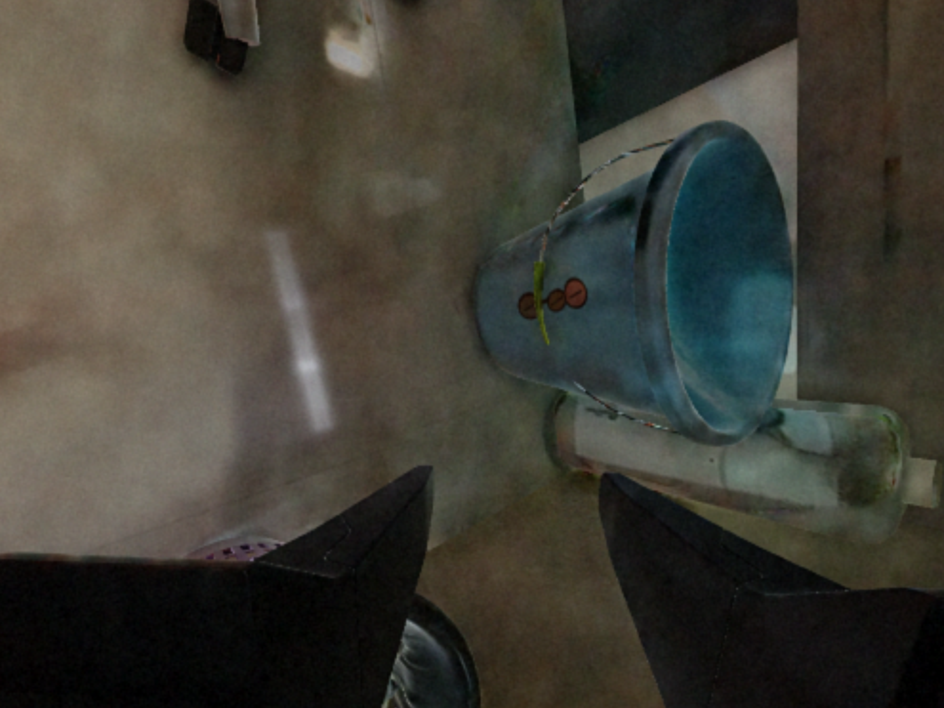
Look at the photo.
Q: The blue bucket — how wide is it in reality (cm)? Digits only.
A: 33.7
Q: What's the camera's distance to the blue bucket (cm)? Digits only.
A: 59.7
